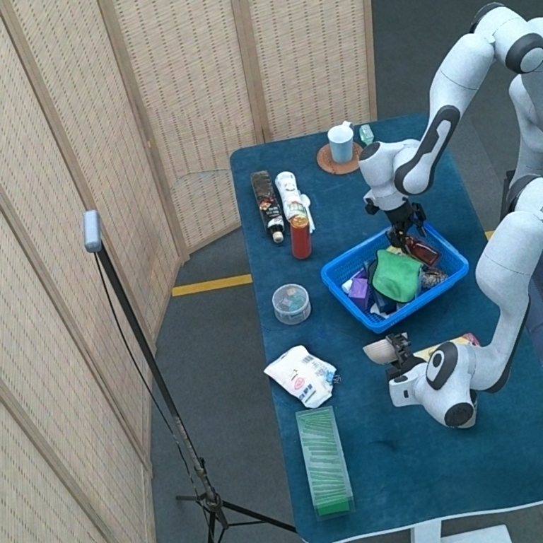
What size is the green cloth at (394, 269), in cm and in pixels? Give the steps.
Actual size ≈ 12.9 cm
Endpoints: (386, 297), (399, 255)
Size in pixels = sqrt((399 - 386)^2 + (297 - 255)^2) = 44 px
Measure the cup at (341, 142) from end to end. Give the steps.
Actual size ≈ 12.2 cm
Endpoints: (341, 125), (341, 163)
Size in pixels = 163 - 125 = 38 px
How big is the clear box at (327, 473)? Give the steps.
Actual size ≈ 26.6 cm
Endpoints: (313, 409), (337, 516)
Size in pixels = sqrt((337 - 313)^2 + (516 - 409)^2) = 110 px
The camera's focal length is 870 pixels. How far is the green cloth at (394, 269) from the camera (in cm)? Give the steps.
Distance = focal length * actual size / size in pixels = 870 * 12.9 / 44 = 255.1 cm
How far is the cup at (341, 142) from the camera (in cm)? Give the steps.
Distance = focal length * actual size / size in pixels = 870 * 12.2 / 38 = 279.3 cm
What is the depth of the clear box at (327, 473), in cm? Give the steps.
Distance = focal length * actual size / size in pixels = 870 * 26.6 / 110 = 210.4 cm
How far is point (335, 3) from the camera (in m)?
3.077
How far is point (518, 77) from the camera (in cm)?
242.8
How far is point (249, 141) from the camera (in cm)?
339.5
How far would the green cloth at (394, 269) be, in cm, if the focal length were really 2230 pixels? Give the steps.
Distance = focal length * actual size / size in pixels = 2230 * 12.9 / 44 = 653.8 cm
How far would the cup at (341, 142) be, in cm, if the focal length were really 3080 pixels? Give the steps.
Distance = focal length * actual size / size in pixels = 3080 * 12.2 / 38 = 988.8 cm
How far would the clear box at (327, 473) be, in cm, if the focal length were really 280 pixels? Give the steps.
Distance = focal length * actual size / size in pixels = 280 * 26.6 / 110 = 67.7 cm
